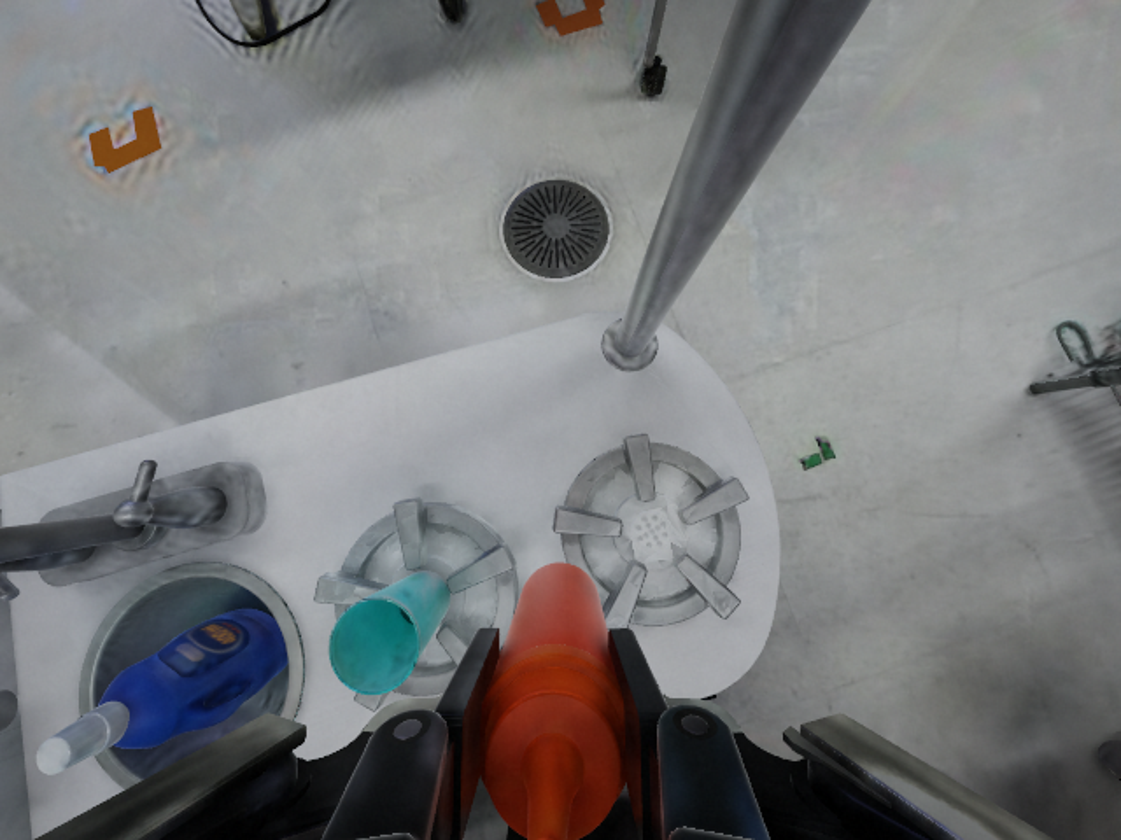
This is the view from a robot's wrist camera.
So which is further, the red ketchup bottle at <531, 741> or the blue bottle at <186, 702>? Tell me briefly. -> The blue bottle, by depth.
Would a 0.07 meters slot accommodate the teal cup widthwise? Return a boolean. -> True
